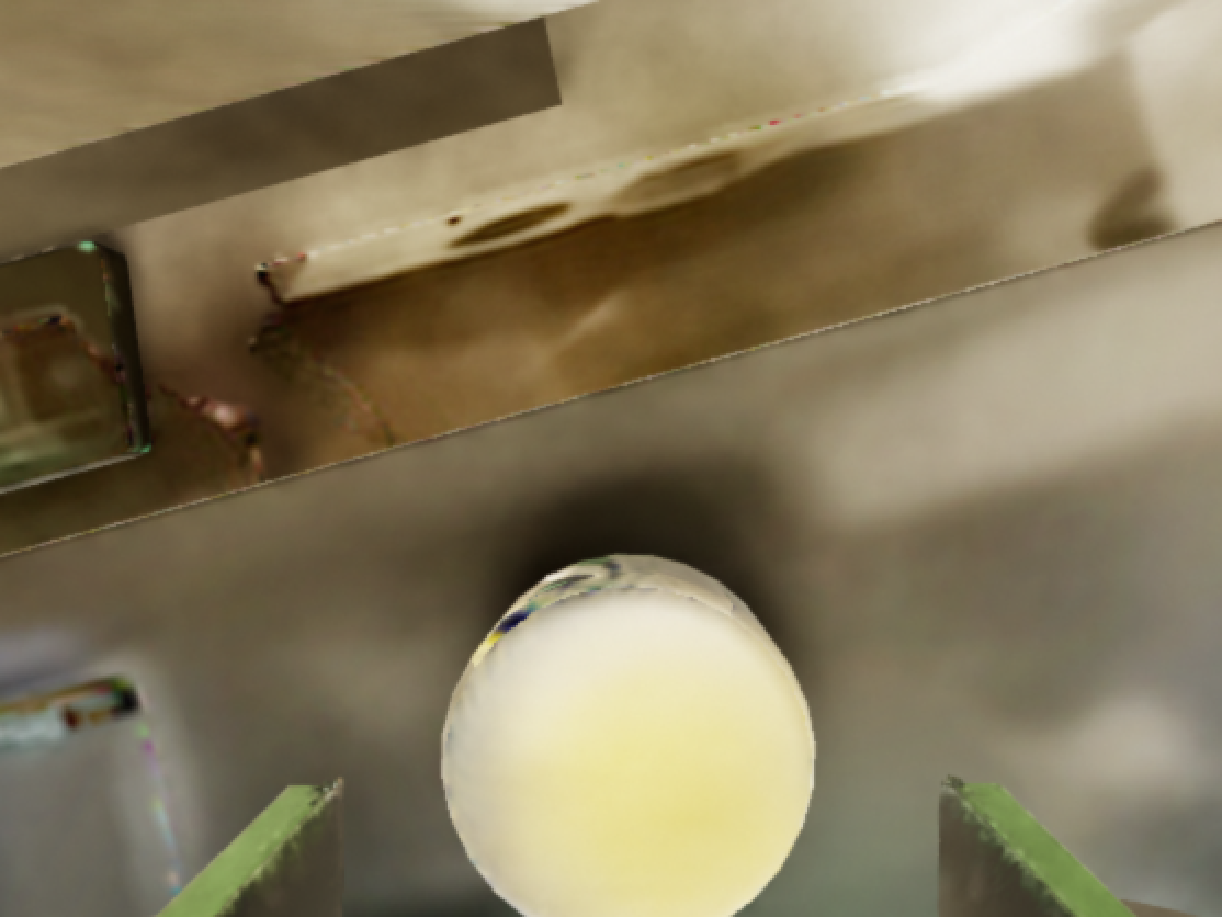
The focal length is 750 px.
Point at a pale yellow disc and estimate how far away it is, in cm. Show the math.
Pixel: (573, 764)
Edge pixels: (512, 605), (739, 907)
Apparent size = sqrt((739 - 512)^2 + (907 - 605)^2) = 378 px
Actual size ≈ 6.6 cm
Depth = focal length * actual size / apparent size = 750 * 6.6 / 378 = 13.1 cm
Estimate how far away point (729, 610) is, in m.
0.13
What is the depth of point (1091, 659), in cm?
16.0
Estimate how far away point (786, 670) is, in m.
0.13
